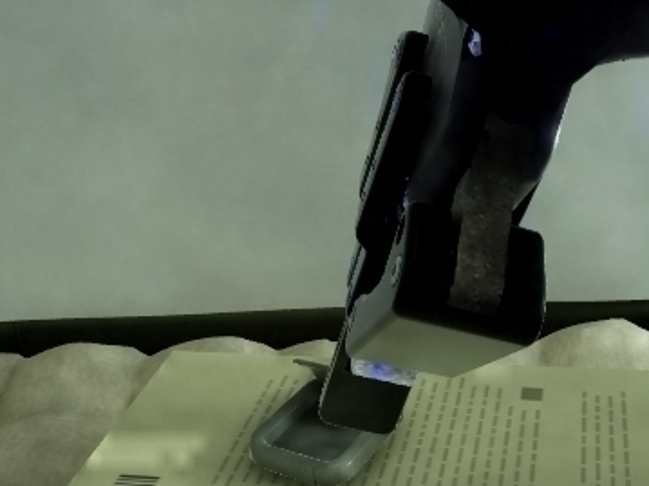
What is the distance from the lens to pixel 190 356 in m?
0.394

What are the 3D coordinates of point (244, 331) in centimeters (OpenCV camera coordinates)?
(-4.5, 5.1, 52.2)

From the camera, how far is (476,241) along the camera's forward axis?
0.155 metres

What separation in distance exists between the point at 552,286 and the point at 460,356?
341 mm

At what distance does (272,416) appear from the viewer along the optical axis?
0.332m

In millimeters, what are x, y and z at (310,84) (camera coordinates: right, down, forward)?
(-7, -84, 469)

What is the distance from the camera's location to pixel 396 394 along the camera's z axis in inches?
9.34

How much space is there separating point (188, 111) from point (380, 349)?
31.8 cm

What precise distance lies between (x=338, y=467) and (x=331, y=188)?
0.705 ft

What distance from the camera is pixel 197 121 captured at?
1.573 ft

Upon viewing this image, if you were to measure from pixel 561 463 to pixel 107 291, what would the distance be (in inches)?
11.74

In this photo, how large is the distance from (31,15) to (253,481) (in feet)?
0.906

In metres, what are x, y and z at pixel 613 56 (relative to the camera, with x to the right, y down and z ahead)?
(0.052, -0.034, 0.154)

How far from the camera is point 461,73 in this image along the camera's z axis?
0.157 m

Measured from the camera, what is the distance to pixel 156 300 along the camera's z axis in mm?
513

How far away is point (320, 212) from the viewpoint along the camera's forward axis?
493 millimetres

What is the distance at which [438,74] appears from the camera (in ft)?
0.579

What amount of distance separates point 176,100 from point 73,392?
0.512 ft
